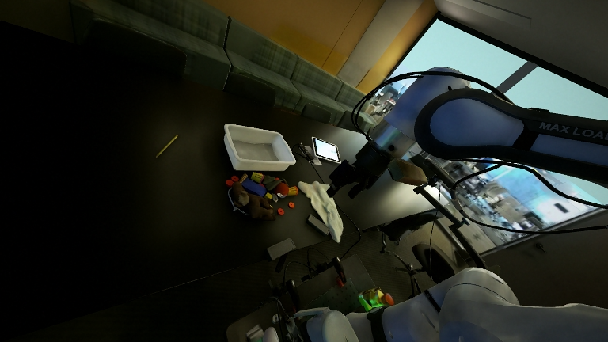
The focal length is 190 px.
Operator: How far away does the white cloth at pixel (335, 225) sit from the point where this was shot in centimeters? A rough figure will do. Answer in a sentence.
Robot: The estimated depth of the white cloth at pixel (335, 225) from the camera is 99 centimetres.
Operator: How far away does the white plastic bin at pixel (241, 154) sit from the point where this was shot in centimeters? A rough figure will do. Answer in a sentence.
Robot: The estimated depth of the white plastic bin at pixel (241, 154) from the camera is 103 centimetres.
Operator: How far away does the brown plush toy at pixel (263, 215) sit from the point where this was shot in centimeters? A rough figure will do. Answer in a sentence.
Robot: The estimated depth of the brown plush toy at pixel (263, 215) from the camera is 80 centimetres.
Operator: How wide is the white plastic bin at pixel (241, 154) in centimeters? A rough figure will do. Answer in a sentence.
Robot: In reality, the white plastic bin at pixel (241, 154) is 36 centimetres wide.
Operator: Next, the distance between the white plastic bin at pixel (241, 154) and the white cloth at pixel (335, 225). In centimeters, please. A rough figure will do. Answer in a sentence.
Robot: The estimated distance from the white cloth at pixel (335, 225) to the white plastic bin at pixel (241, 154) is 63 centimetres.
